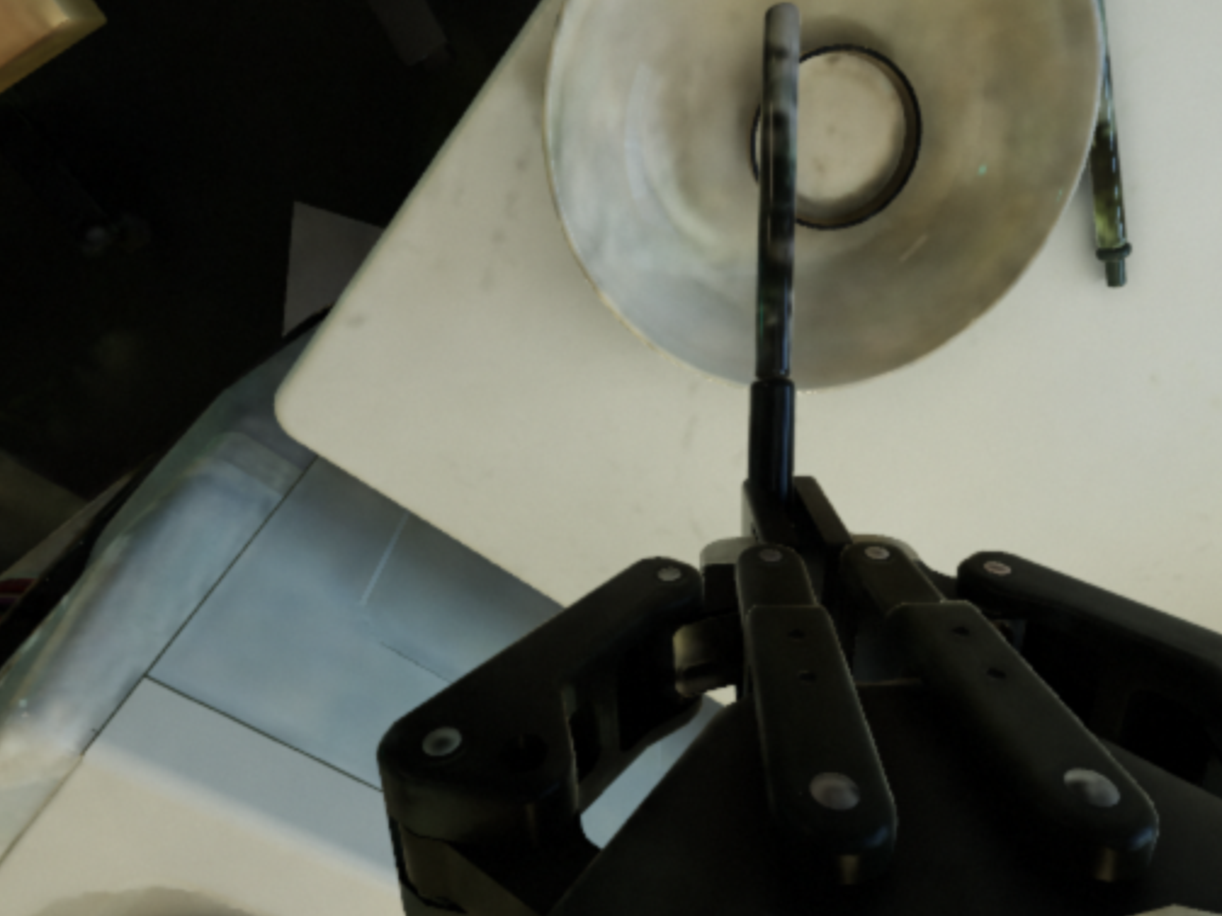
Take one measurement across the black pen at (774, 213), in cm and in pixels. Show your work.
Actual size ≈ 10.8 cm
Edges: (771, 490), (777, 2)
Size in pixels = sqrt((777 - 771)^2 + (490 - 2)^2) = 488 px
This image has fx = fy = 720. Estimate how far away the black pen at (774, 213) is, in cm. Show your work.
Depth = focal length * actual size / size in pixels = 720 * 10.8 / 488 = 15.9 cm
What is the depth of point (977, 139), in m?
0.213
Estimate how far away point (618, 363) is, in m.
0.265
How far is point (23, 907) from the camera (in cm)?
28.5
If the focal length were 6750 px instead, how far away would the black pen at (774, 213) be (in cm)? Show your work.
Depth = focal length * actual size / size in pixels = 6750 * 10.8 / 488 = 149.4 cm
